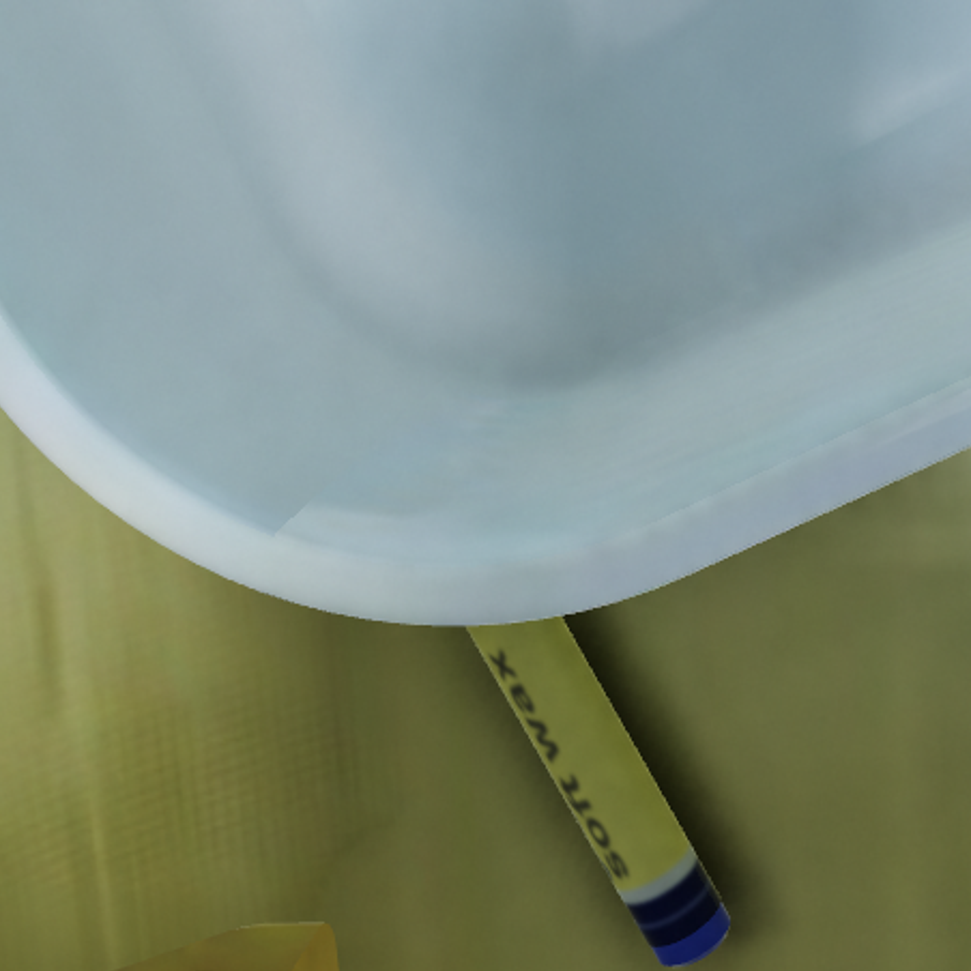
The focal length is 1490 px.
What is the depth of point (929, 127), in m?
0.17
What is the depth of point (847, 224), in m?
0.17
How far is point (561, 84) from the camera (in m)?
0.17
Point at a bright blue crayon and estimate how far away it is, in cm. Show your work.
Pixel: (546, 707)
Edges: (567, 802), (642, 759)
Span in pixels = sqrt((642 - 567)^2 + (802 - 759)^2) = 86 px
True span ≈ 1.0 cm
Depth = focal length * true span / span in pixels = 1490 * 1.0 / 86 = 17.3 cm
